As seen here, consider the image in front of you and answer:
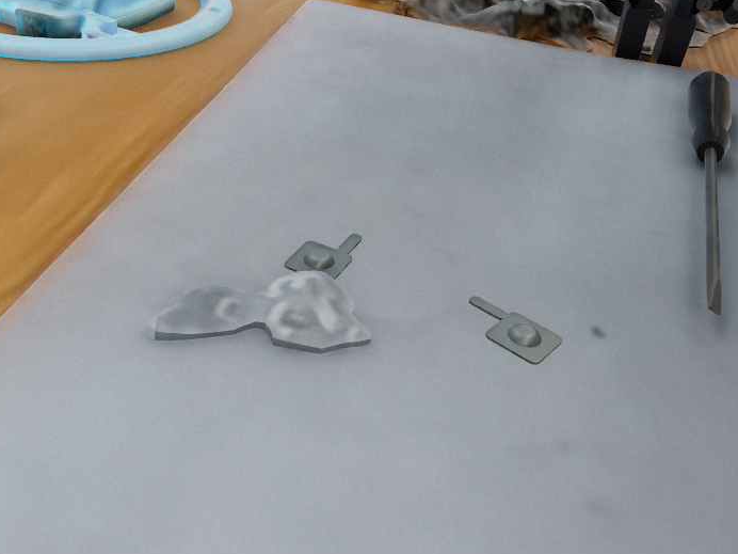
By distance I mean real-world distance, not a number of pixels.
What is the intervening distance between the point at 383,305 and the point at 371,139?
6.3 centimetres

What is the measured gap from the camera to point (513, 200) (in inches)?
7.02

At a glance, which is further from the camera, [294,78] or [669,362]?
[294,78]

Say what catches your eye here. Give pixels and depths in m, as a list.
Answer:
- grey domed plate [329,255]: 0.149 m

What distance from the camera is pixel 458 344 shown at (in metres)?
0.136

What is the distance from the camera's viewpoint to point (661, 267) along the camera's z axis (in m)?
0.164

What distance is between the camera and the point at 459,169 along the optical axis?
18.7 centimetres

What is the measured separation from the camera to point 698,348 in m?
0.144

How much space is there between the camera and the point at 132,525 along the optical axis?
0.330 ft

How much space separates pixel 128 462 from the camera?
0.354 ft

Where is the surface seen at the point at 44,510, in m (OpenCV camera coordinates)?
(-0.039, 0.028, 0.100)

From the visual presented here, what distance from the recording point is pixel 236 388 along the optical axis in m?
0.122

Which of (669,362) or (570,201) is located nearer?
(669,362)

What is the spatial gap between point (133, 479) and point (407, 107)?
0.132 m

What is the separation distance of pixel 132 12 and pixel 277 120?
0.088 m

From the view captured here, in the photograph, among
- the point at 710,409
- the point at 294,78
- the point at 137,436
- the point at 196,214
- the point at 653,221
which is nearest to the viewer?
the point at 137,436

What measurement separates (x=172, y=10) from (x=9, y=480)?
0.661ft

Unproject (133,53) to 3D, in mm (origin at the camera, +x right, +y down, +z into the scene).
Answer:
(-67, -64, 233)
